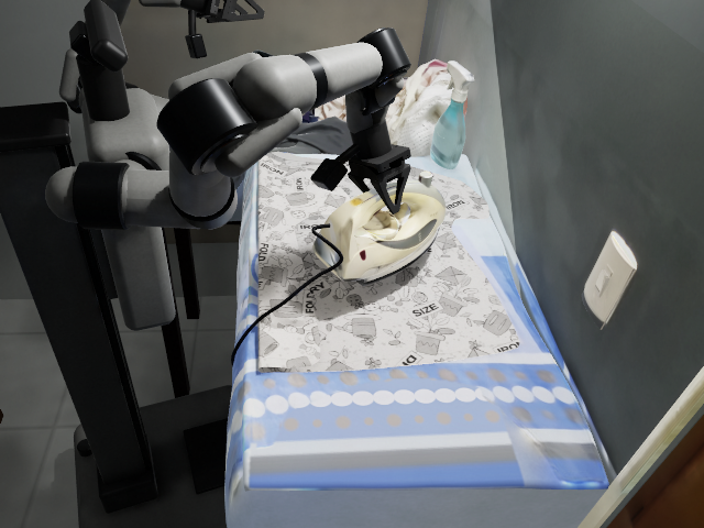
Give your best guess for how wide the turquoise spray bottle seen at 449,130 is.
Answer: 7.6 centimeters.
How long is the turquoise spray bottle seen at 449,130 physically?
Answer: 14.8 centimeters.
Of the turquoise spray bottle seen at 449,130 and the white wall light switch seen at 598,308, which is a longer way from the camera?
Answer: The turquoise spray bottle.
